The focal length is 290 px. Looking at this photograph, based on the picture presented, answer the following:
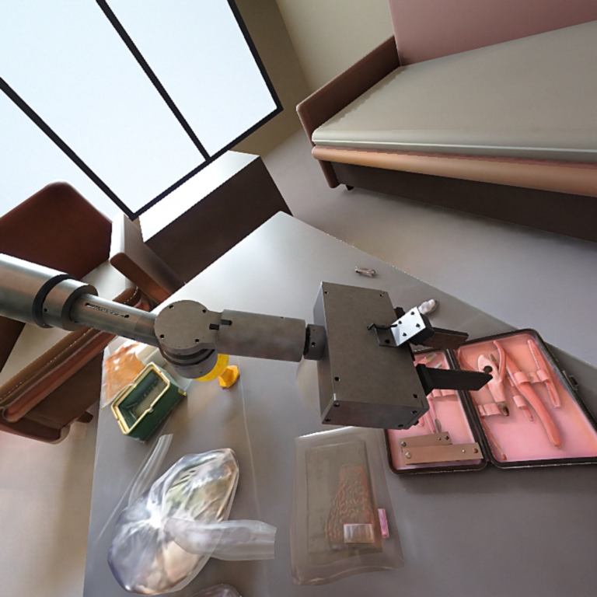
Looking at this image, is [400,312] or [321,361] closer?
[321,361]

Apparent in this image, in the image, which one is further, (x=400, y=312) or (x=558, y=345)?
(x=558, y=345)

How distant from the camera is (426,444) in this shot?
0.331m

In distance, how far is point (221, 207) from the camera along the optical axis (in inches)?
51.73

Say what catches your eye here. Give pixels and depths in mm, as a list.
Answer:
- medium silver nail clipper [427,438]: 334 mm
- pink manicure case [518,445]: 302 mm
- large silver nail clipper [424,458]: 322 mm
- translucent plastic packet [343,524]: 319 mm
- green rectangular container [142,407]: 597 mm
- clear plastic bag [193,512]: 364 mm

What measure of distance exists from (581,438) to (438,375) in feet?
0.508

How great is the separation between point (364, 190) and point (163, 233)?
1125mm

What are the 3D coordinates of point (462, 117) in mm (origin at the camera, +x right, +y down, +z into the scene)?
(508, -561, 899)

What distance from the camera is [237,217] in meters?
1.366

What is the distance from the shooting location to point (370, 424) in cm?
25.8

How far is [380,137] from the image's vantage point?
111.5cm

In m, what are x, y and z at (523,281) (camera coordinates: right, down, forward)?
(0.699, -0.054, 0.899)

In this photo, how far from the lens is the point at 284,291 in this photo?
66.1 cm

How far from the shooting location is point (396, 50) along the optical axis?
1574 mm

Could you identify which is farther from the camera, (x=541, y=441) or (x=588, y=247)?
(x=588, y=247)

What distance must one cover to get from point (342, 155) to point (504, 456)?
1338 millimetres

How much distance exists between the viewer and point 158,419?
1.825ft

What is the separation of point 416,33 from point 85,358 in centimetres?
208.9
